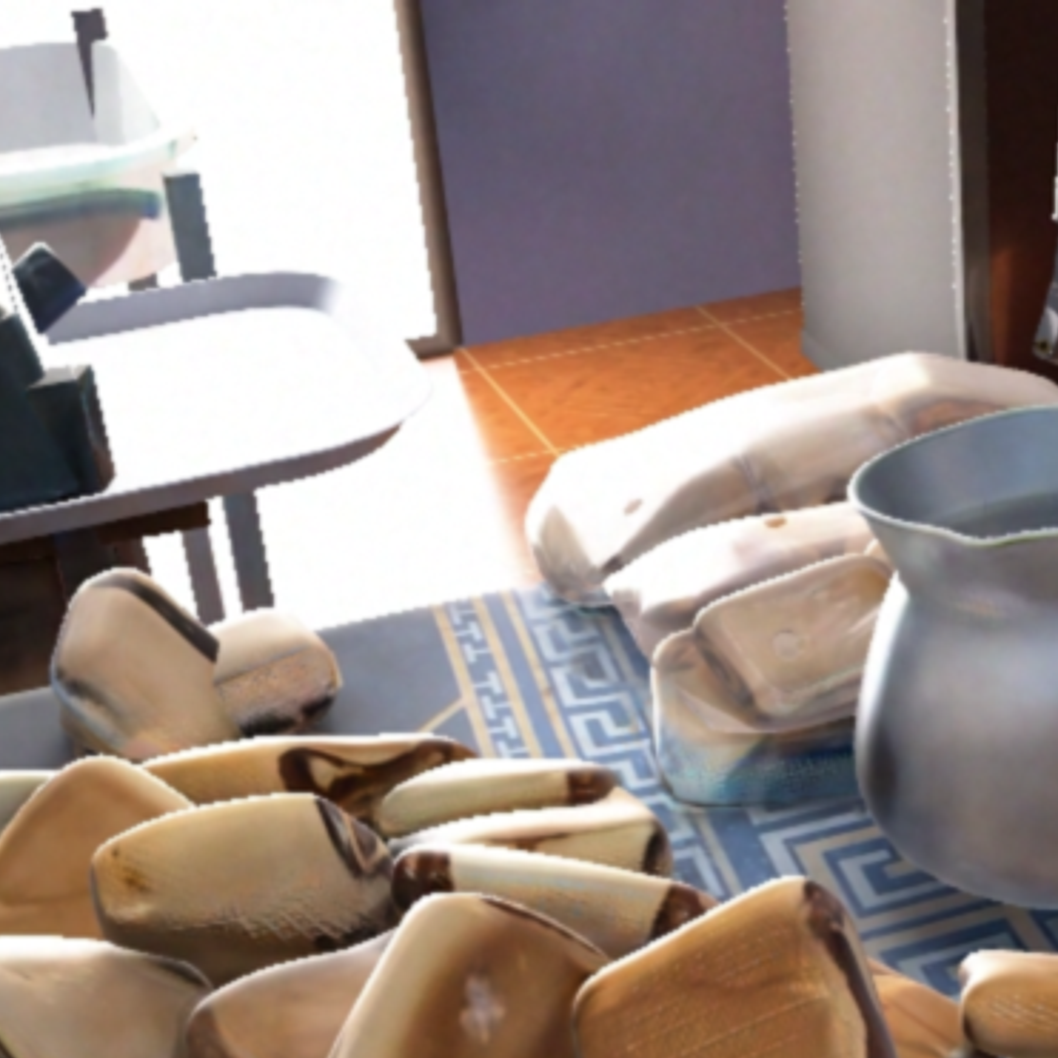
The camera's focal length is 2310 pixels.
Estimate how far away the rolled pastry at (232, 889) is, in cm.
77.0
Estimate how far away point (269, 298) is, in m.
1.55
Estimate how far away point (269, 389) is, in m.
1.40
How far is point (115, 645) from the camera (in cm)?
102.3
